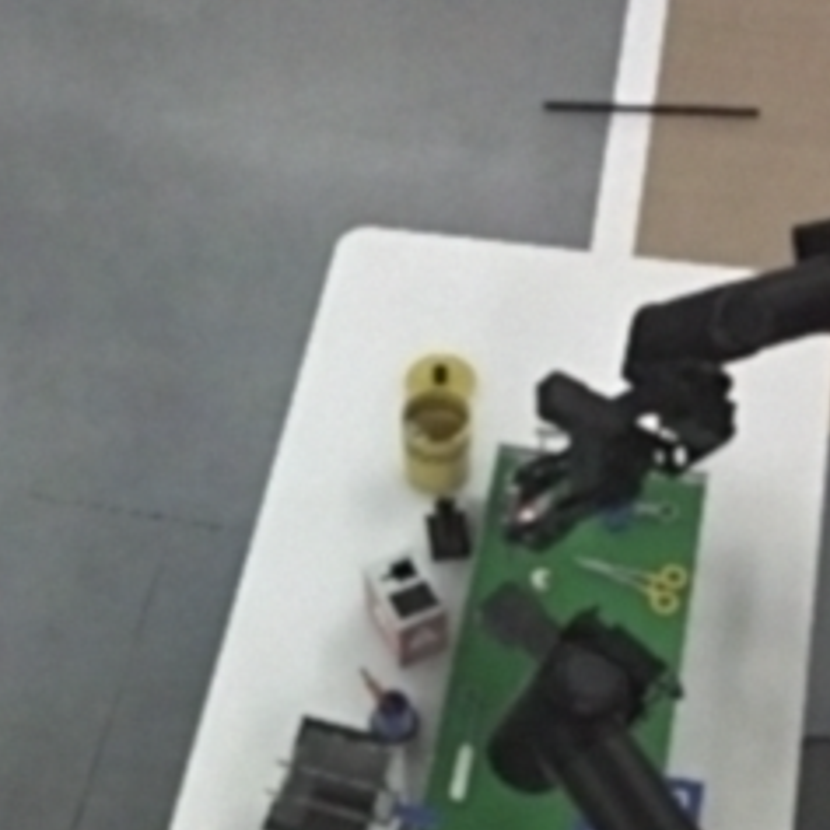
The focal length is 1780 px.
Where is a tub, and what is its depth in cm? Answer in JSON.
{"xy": [425, 464], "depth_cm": 206.1}
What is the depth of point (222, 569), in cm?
303.6
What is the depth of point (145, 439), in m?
3.200
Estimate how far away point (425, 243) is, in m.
2.327
